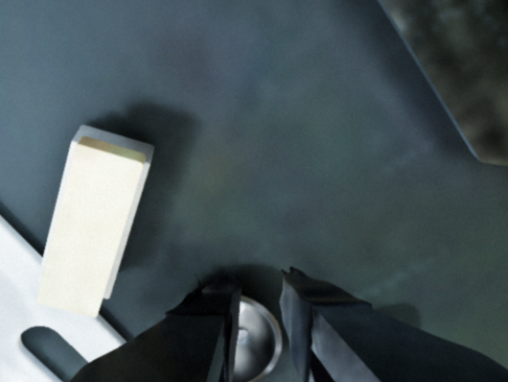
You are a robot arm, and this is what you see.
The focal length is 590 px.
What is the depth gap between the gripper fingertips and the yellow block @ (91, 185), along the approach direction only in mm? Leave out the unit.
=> 83
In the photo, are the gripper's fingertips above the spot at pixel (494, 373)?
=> Yes
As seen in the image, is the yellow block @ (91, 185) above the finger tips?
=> Yes
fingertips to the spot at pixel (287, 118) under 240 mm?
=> Yes
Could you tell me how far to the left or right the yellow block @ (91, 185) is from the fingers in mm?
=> left 60
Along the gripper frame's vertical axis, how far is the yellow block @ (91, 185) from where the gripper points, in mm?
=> down 12
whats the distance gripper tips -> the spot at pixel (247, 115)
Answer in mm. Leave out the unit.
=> 117
